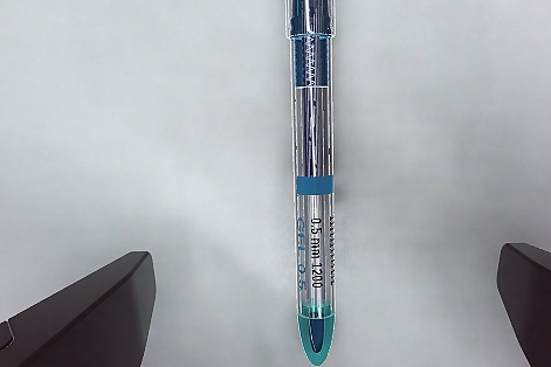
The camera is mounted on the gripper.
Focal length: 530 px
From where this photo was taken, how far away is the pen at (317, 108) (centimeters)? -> Roughly 12.7 cm.
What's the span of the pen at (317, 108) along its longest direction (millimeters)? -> It measures roughly 84 mm.
